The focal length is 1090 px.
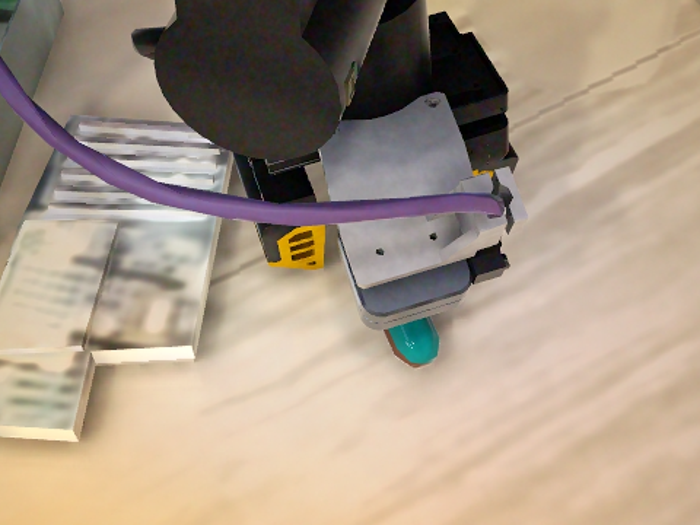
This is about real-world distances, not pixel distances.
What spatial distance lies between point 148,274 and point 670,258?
0.236 m

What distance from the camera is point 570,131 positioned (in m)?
0.549

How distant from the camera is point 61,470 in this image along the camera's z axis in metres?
0.450

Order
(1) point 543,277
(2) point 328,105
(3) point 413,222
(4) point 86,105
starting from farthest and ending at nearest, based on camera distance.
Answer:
(4) point 86,105
(1) point 543,277
(3) point 413,222
(2) point 328,105

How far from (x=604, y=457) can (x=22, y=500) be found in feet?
0.775

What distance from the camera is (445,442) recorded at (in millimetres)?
450

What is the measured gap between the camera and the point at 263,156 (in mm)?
335

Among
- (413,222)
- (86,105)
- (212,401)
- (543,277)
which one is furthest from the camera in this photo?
(86,105)

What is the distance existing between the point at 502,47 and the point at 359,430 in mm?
240

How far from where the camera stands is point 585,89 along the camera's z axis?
1.855 feet

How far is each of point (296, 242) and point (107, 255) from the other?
91 mm

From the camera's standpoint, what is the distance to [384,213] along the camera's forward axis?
12.64 inches

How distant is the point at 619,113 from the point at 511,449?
19.9 centimetres

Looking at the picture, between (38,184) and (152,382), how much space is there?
11.8cm

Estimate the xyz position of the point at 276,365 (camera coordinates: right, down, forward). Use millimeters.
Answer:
(-32, 45, 475)

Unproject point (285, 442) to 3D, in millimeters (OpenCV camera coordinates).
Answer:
(-27, 75, 453)

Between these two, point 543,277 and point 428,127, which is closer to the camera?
point 428,127

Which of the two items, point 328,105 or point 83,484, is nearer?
point 328,105

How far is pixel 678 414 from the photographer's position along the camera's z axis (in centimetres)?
45.4

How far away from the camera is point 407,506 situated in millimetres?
434

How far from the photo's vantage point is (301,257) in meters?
0.482

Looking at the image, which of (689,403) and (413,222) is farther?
(689,403)

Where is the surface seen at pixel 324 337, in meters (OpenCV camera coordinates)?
(-0.011, 0.033, 0.483)
